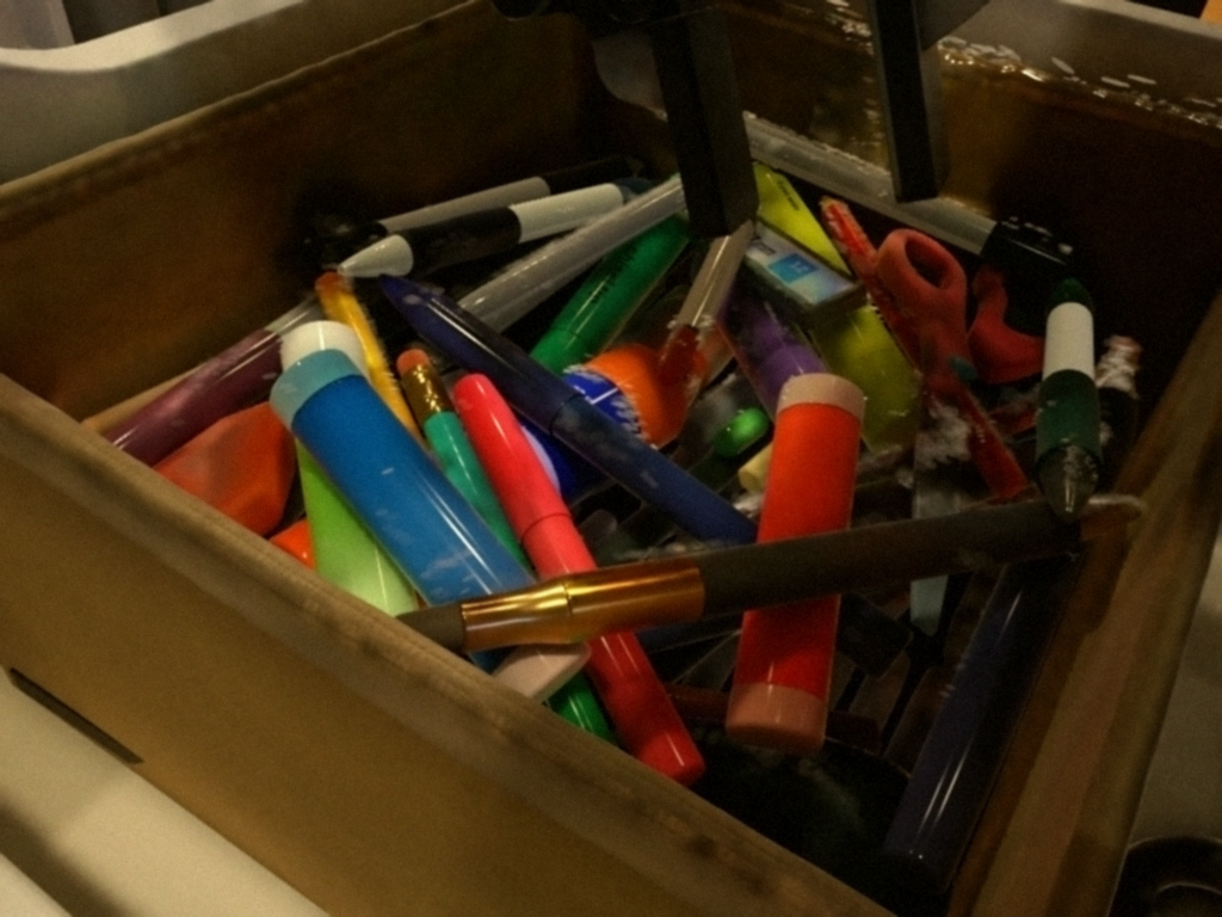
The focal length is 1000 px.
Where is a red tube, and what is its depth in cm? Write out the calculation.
Location: (806, 505)
Endpoints: (771, 455), (856, 468)
Span in the image = sqrt((856 - 771)^2 + (468 - 455)^2) = 86 px
Physical span ≈ 1.6 cm
Depth = focal length * physical span / span in the image = 1000 * 1.6 / 86 = 18.6 cm
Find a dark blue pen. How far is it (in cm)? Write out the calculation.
Location: (716, 519)
Endpoints: (547, 433), (579, 390)
Span in the image = sqrt((579 - 547)^2 + (433 - 390)^2) = 54 px
Physical span ≈ 1.1 cm
Depth = focal length * physical span / span in the image = 1000 * 1.1 / 54 = 20.4 cm
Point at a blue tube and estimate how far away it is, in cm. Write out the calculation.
Location: (319, 408)
Endpoints: (353, 508), (426, 451)
Span in the image = sqrt((426 - 353)^2 + (508 - 451)^2) = 93 px
Physical span ≈ 1.5 cm
Depth = focal length * physical span / span in the image = 1000 * 1.5 / 93 = 16.1 cm
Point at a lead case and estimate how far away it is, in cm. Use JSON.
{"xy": [798, 283], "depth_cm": 25.0}
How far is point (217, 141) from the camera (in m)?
0.212
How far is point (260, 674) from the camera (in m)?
0.137
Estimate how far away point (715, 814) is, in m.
0.101
